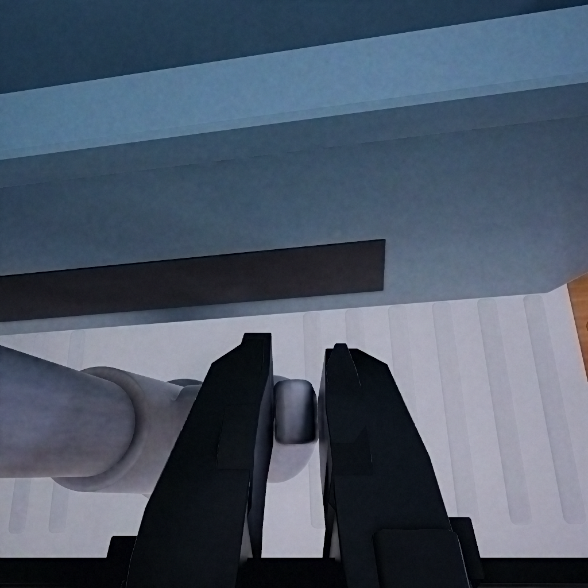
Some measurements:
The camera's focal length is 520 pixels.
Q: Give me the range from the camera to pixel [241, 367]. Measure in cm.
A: 9.0 cm
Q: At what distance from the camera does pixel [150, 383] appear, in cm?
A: 15.7 cm
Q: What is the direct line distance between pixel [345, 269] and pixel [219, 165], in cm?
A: 5.8 cm
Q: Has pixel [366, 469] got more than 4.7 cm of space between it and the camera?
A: Yep
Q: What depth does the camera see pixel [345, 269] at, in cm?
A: 11.6 cm
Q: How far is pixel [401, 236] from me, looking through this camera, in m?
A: 0.095 m
